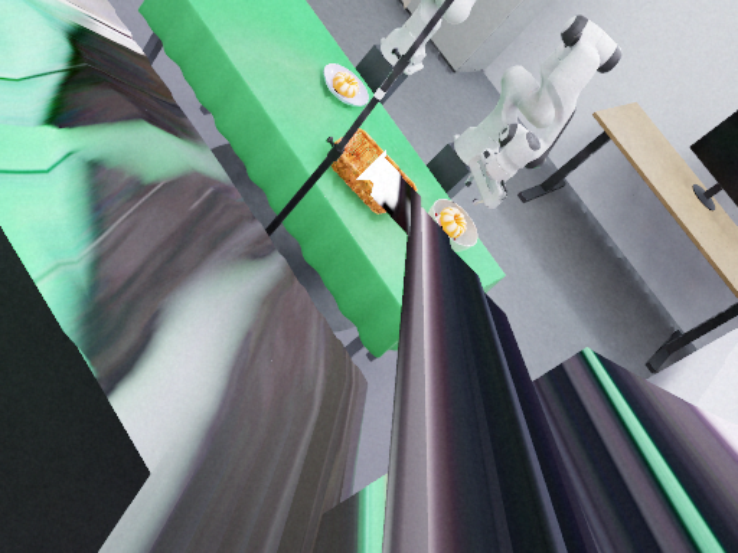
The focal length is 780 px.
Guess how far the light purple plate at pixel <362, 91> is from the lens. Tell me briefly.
The camera is 2.98 m from the light purple plate at pixel <362, 91>.
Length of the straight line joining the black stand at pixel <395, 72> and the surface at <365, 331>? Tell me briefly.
About 0.88 m.
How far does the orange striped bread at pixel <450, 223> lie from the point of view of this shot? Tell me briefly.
2.71 m or so.
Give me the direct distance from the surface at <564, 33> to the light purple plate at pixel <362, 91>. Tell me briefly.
Close to 0.79 m.
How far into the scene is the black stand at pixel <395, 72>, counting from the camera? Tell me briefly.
1.99 m or so.
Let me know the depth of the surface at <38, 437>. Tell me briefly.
Estimated at 2.28 m.
